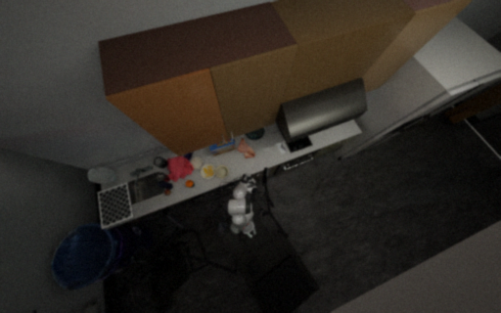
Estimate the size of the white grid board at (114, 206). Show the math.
Real size ~ 38.8 cm
Endpoints: (111, 187), (117, 222)
Size in the image = sqrt((117 - 111)**2 + (222 - 187)**2) = 36 px
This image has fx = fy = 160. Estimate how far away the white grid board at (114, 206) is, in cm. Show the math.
Depth = focal length * real size / size in the image = 160 * 38.8 / 36 = 172.4 cm
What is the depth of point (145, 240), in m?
2.21
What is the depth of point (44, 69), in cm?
81.5
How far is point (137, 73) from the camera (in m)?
0.73
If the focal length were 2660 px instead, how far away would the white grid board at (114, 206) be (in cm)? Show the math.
Depth = focal length * real size / size in the image = 2660 * 38.8 / 36 = 2866.9 cm
